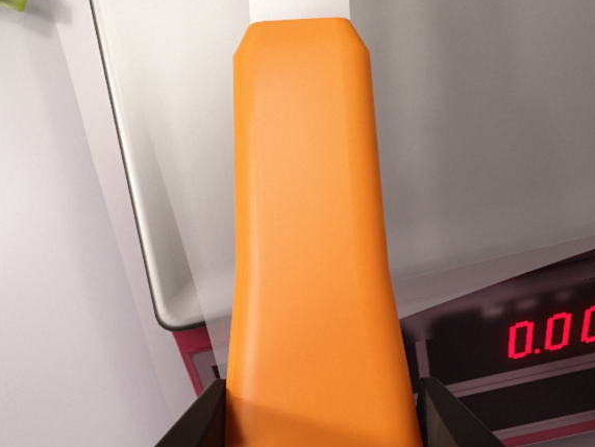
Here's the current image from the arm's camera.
Operator: Let me know whether the surface at <289, 240> is farther from the camera than 50mm.
Robot: yes
Operator: Can you tell how far the orange utility knife seen at <341, 398> is from the camera in millimeters?
Robot: 97mm
Operator: Depth reading at the surface at <94, 125> in millimeters?
Robot: 278mm
Operator: From the camera's point of view, which is nearer: the surface at <246, 98> or the surface at <554, 404>?
Robot: the surface at <246, 98>
Operator: What's the depth to the surface at <546, 275> in millimeters?
Robot: 187mm
Operator: The orange utility knife seen at <341, 398> is how far from the surface at <94, 125> in millimeters?
Robot: 223mm
Operator: I'd like the distance from the camera to the surface at <447, 426>. Report lengths in millimeters.
Robot: 85mm
